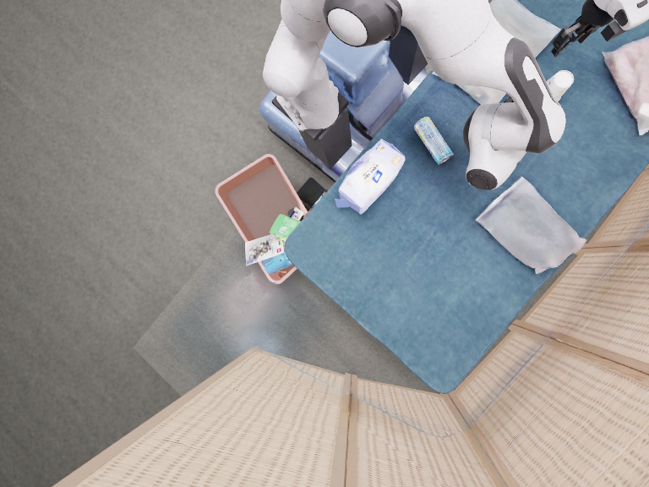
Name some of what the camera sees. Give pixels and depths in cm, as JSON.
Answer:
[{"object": "blue drink can", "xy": [433, 143], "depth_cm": 103.3}, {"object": "frosted plastic bag", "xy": [537, 226], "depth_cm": 98.5}]

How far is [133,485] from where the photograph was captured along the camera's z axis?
69.5 centimetres

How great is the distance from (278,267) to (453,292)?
0.914 metres

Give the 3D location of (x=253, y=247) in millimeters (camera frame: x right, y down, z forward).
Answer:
(-367, 20, 1706)

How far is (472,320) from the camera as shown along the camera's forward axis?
1.029m

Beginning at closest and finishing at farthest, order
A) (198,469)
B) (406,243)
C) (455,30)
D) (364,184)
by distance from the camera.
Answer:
1. (455,30)
2. (198,469)
3. (364,184)
4. (406,243)

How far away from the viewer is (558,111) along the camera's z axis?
2.027 ft

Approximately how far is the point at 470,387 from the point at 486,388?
12.1 cm

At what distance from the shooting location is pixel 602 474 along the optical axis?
814 millimetres

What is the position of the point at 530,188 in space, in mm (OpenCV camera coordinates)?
(630, -167, 1018)

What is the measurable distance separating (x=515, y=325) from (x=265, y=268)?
1287 mm

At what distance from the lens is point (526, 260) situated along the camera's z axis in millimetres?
997

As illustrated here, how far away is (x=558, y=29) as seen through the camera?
103.8 centimetres

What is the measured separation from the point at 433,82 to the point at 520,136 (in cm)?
55.3

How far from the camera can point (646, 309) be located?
42.13 inches

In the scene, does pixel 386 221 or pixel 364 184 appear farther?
pixel 386 221

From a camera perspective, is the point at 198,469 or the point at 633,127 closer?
the point at 198,469

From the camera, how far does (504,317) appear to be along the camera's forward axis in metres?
1.018
